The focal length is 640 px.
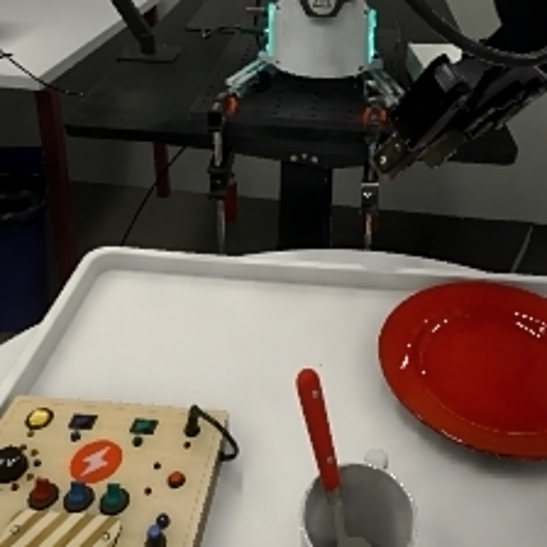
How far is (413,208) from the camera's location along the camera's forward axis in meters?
2.306

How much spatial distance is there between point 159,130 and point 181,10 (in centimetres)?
56.9

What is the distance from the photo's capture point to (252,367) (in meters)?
0.709

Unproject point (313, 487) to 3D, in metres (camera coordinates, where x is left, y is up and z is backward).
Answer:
(-0.032, -0.146, -0.486)

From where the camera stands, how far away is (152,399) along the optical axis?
67.9 centimetres

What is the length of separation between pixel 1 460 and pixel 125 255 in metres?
0.306

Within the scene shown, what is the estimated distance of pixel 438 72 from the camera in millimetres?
305

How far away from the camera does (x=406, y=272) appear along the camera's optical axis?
0.792 metres

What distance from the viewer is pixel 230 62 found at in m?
1.006

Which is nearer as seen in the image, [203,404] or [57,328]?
[203,404]

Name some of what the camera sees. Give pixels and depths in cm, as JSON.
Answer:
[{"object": "red plate", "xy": [484, 335], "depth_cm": 73.5}, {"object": "wooden busy board", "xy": [13, 509], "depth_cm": 56.1}, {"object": "red handled utensil", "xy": [313, 404], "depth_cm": 46.4}]

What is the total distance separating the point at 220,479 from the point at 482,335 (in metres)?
0.326

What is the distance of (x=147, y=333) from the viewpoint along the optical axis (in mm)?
752

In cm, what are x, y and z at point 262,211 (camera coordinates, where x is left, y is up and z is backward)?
(3.0, 23.2, -231.7)

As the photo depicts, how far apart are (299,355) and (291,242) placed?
0.318 meters

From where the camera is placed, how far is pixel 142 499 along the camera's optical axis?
0.561 m
